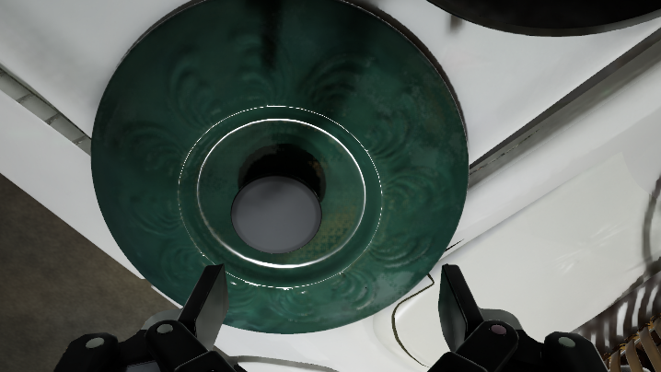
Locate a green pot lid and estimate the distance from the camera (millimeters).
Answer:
[252,117], 273 millimeters

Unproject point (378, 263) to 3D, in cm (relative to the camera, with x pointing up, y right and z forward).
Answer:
(-5.2, 3.2, 31.4)

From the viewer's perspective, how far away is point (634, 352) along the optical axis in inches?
13.77

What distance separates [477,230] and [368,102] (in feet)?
0.419

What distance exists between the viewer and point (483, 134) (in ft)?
1.000

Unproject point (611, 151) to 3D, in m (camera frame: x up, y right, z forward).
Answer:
(0.022, 0.182, 0.303)

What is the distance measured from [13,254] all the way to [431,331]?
1460mm

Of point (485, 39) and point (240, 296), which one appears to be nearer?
point (485, 39)

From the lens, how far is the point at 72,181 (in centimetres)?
35.4

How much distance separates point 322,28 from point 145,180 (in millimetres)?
139

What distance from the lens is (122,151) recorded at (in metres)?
0.285

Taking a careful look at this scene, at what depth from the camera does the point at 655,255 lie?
1.110 feet

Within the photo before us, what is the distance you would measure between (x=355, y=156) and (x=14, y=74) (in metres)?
0.228

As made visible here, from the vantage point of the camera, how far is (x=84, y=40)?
0.271 m

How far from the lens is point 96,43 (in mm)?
272

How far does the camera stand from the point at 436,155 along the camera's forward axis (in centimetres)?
28.9

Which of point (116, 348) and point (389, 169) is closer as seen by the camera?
point (116, 348)

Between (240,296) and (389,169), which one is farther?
(240,296)
